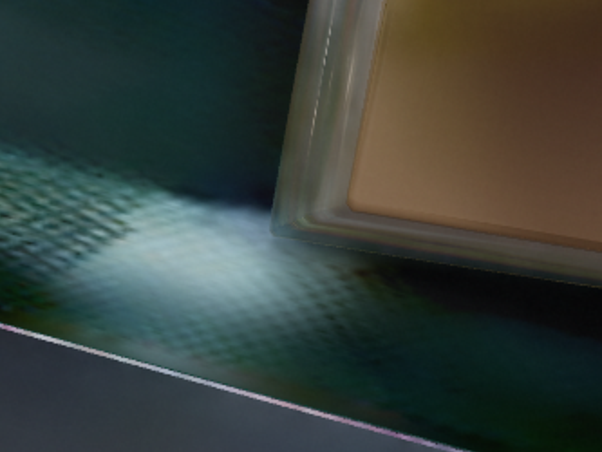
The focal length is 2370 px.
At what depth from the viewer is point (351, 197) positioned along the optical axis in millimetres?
477

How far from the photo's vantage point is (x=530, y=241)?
1.578ft

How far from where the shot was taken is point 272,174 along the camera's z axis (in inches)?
30.09

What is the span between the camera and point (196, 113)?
76.2 centimetres

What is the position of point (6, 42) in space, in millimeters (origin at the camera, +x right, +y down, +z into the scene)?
(-95, -59, 758)

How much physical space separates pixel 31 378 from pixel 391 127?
3.571 ft

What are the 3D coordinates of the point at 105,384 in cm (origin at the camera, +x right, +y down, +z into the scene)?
(-12.7, 10.3, 154.3)

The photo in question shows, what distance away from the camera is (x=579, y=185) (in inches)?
18.82

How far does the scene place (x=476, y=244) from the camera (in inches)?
21.84

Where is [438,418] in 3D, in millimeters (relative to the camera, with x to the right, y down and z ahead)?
(44, 62, 769)

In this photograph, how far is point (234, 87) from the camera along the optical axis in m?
0.763

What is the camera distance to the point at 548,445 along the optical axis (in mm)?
772

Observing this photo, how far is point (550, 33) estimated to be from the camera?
47.7cm
